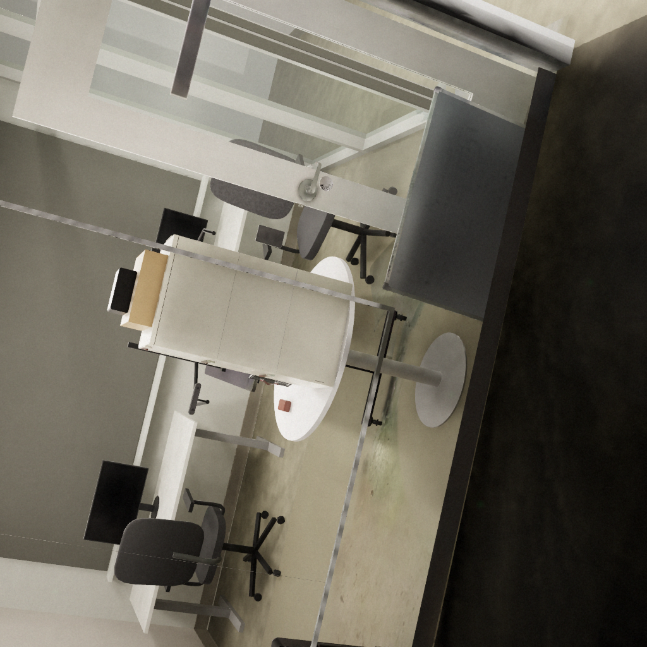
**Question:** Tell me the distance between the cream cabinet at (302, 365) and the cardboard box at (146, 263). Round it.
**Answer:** Roughly 0.8 m

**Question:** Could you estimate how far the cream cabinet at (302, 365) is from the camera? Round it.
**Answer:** Roughly 3.7 m

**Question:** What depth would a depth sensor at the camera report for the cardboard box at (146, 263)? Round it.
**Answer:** Roughly 3.5 m

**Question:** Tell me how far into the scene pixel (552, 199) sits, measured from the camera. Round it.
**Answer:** Roughly 3.8 m

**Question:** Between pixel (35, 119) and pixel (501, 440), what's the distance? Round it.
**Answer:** Roughly 2.4 m

